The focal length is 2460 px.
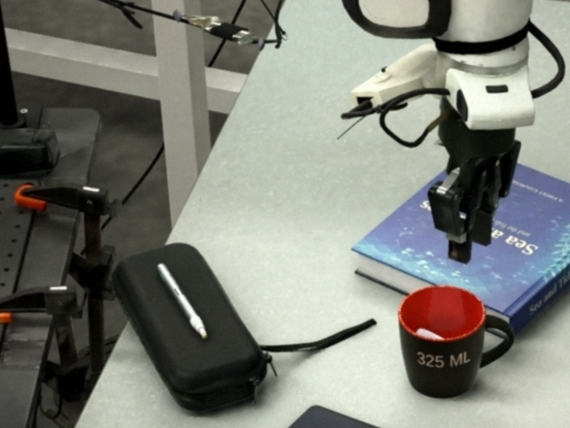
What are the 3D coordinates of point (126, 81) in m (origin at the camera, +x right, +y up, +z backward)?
(-0.256, 0.214, -3.984)

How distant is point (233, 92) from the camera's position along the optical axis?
391.0 centimetres

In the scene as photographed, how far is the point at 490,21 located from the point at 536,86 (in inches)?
27.55

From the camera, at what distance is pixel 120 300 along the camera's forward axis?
2.608 metres

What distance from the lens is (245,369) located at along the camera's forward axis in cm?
248.8

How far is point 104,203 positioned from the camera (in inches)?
105.34

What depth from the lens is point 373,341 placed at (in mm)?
2586

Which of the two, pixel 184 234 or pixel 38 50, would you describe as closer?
pixel 184 234

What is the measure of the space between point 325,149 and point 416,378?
0.451 meters

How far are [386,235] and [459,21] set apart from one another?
0.451m

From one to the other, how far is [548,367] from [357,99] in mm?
387

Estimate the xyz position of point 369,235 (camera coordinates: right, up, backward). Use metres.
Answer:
(0.092, -0.024, -2.678)

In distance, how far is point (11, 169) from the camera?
276.6 centimetres

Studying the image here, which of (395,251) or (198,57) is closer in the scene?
(395,251)

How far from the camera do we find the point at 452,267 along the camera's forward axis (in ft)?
8.612

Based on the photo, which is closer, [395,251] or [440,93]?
[440,93]

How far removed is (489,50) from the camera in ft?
7.488

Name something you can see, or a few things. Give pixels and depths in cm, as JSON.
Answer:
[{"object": "black cup", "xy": [432, 378], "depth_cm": 248.6}, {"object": "silver marker pen", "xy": [199, 328], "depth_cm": 251.8}, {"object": "black zip case", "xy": [217, 375], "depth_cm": 248.0}]
